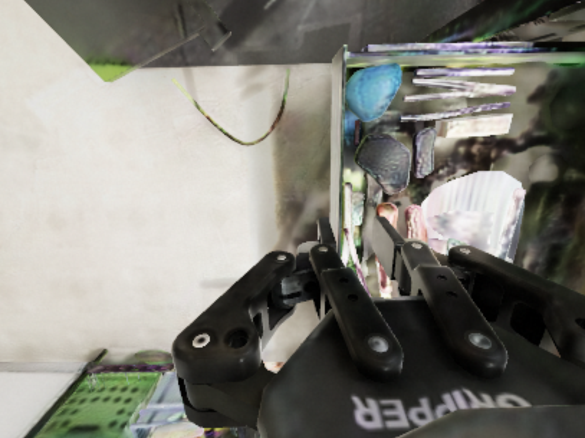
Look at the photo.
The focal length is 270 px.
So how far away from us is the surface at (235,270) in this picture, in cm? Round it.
Close to 112 centimetres.
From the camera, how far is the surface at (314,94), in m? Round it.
It's about 0.86 metres away.
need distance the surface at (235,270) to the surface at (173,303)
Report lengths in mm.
About 312 millimetres.
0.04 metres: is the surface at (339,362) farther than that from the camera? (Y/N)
Y
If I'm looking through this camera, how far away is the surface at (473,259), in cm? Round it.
Roughly 11 centimetres from the viewpoint.
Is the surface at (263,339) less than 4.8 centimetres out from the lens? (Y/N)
N
